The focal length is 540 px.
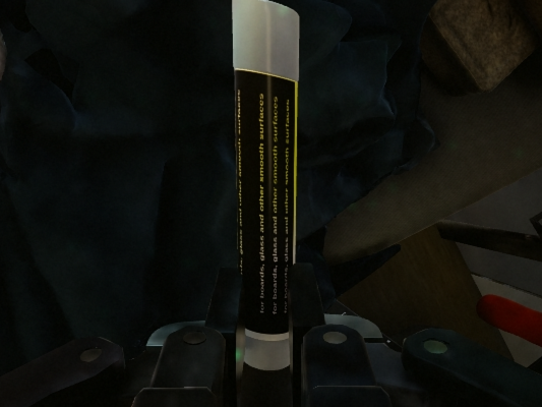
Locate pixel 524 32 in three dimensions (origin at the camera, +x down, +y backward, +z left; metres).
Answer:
(-0.079, -0.248, -0.116)

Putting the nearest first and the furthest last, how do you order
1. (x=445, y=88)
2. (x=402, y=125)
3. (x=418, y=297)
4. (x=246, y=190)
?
(x=246, y=190), (x=402, y=125), (x=445, y=88), (x=418, y=297)

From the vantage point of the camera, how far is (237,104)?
13.1 cm

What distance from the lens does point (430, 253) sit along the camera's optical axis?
113.7 centimetres

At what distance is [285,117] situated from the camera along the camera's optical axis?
13.1 cm

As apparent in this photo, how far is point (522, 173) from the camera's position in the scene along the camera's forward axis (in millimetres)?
307

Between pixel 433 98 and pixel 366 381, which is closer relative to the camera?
pixel 366 381

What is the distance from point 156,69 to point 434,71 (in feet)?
0.487

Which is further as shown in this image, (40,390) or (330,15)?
(330,15)

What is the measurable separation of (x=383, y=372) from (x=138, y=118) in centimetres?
12.7

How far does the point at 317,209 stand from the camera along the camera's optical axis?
0.221m

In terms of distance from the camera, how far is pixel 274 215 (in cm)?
13.5

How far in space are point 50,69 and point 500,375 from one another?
17.8 cm

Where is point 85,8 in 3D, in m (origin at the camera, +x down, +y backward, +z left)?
(-0.054, -0.149, 0.051)

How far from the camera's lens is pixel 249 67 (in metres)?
0.125

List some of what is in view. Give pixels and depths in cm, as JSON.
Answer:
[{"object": "black marker", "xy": [266, 63], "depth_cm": 12.5}]

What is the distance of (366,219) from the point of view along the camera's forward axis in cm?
27.7

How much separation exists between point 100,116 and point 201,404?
0.434 feet
